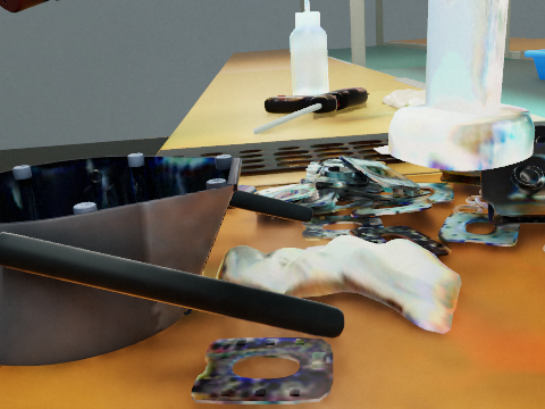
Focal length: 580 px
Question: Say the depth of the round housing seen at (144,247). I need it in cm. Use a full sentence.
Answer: The round housing seen at (144,247) lies at roughly 23.5 cm from the camera.

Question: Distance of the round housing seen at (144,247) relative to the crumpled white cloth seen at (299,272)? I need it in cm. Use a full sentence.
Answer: From the crumpled white cloth seen at (299,272) to the round housing seen at (144,247) it is 7.4 cm.

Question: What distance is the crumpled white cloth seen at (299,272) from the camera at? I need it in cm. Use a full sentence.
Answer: The distance between the lens and the crumpled white cloth seen at (299,272) is 26.8 cm.

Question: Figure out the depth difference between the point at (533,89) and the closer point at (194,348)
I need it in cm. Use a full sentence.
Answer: Along the optical axis, the point at (533,89) is offset behind the point at (194,348) by 87.2 cm.

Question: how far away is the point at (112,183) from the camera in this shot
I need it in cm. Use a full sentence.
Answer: Seen from the camera, the point at (112,183) lies at a depth of 33.2 cm.

